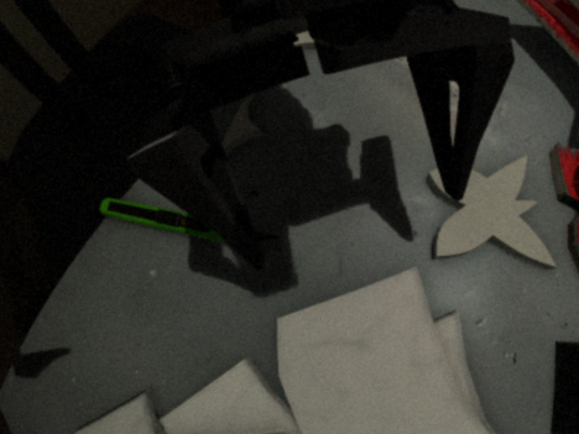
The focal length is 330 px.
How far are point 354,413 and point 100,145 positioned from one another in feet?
2.45

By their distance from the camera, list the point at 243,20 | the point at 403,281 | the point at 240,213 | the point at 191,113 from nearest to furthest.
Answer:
the point at 243,20 → the point at 191,113 → the point at 240,213 → the point at 403,281

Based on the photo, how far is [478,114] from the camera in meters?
0.11

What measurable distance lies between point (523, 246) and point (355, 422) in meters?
0.15

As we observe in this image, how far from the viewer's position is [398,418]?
154 mm

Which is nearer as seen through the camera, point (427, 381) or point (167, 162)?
point (167, 162)

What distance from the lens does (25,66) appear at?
48.7 centimetres

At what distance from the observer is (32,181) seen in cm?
70.9

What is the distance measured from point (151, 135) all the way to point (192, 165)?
0.087 ft

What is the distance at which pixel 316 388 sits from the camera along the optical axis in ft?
0.56

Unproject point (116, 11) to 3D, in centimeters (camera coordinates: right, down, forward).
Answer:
(-89.8, -98.5, 129.4)

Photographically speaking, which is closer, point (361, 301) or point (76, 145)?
point (361, 301)

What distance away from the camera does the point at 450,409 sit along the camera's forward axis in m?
0.15

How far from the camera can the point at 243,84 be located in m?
0.14

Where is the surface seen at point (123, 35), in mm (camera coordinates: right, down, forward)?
(-529, -539, 834)

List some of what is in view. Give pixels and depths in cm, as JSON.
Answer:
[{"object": "white foam block", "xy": [353, 401], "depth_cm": 16.3}]

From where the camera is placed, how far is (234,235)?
0.445 ft
